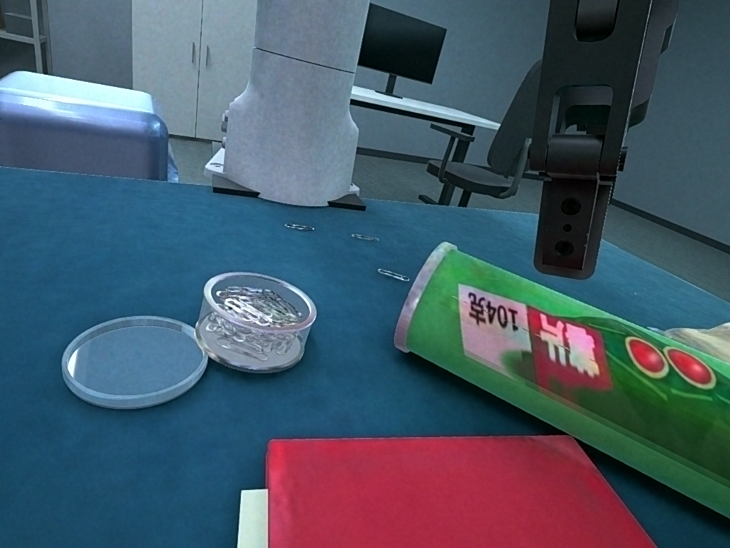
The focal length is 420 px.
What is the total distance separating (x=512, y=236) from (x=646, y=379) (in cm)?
37.8

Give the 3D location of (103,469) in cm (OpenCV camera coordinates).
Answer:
(-9.7, 7.2, 15.6)

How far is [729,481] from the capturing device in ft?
0.591

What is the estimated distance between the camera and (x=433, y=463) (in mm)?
181

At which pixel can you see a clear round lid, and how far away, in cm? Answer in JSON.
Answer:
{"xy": [127, 370], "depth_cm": 19.8}

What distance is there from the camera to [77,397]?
181 mm

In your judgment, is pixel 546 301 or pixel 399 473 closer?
pixel 399 473

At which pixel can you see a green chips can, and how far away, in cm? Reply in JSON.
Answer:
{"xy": [671, 383], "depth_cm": 18.9}

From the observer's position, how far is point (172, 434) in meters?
0.176

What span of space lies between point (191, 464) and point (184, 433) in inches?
0.63

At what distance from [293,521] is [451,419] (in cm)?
10.5

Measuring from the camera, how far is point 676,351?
0.200m

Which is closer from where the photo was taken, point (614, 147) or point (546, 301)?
point (614, 147)

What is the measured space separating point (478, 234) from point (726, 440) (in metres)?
0.367

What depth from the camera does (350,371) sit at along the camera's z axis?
0.238m

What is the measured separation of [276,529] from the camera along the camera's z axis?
141mm

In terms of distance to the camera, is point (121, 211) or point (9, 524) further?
point (121, 211)

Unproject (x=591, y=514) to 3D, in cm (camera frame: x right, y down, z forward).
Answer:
(9.4, 10.0, 17.6)

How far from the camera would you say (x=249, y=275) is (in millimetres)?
247
